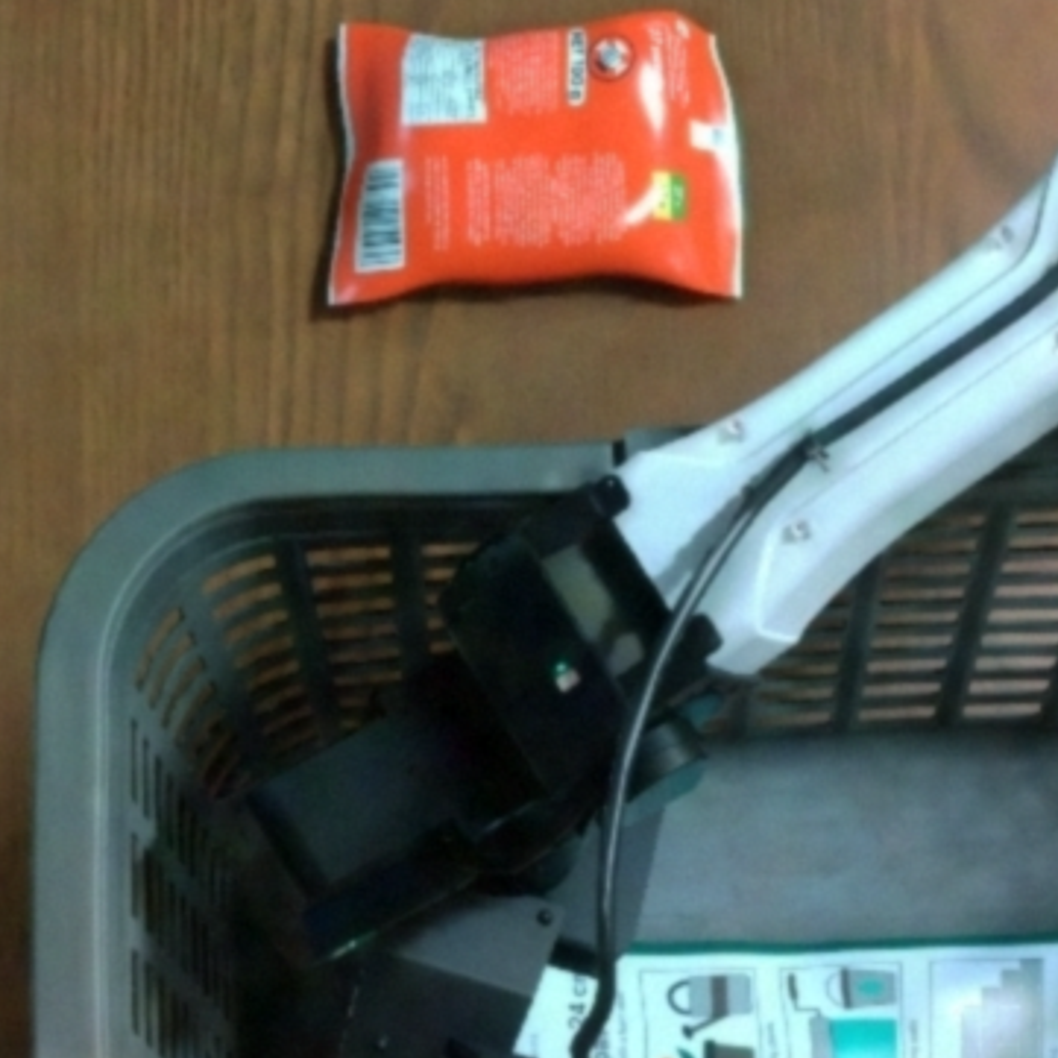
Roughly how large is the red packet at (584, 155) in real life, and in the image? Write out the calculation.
Actual size ~ 14.4 cm
Opposite edges: (346, 161), (735, 152)
Size in the image = sqrt((735 - 346)**2 + (161 - 152)**2) = 389 px
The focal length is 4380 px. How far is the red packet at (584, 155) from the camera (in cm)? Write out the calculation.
Depth = focal length * actual size / size in the image = 4380 * 14.4 / 389 = 162.1 cm
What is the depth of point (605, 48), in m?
1.61
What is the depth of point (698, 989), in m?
1.49
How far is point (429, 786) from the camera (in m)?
1.28
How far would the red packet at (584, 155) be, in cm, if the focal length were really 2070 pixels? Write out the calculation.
Depth = focal length * actual size / size in the image = 2070 * 14.4 / 389 = 76.6 cm
